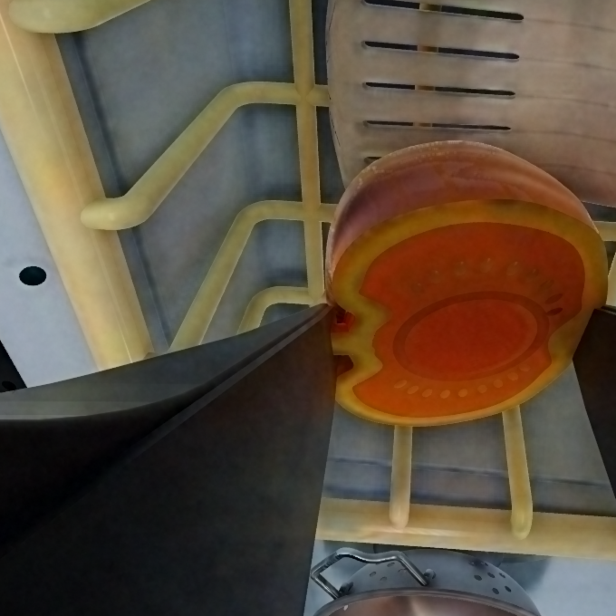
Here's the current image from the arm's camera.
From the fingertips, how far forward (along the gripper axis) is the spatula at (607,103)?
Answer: 0.9 inches.
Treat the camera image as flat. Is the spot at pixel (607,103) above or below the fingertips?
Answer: The spot at pixel (607,103) appears above the fingertips in the camera image.
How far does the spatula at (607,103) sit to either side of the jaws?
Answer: Approximately 1.0 inches right.
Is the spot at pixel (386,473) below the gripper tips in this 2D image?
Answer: Yes.
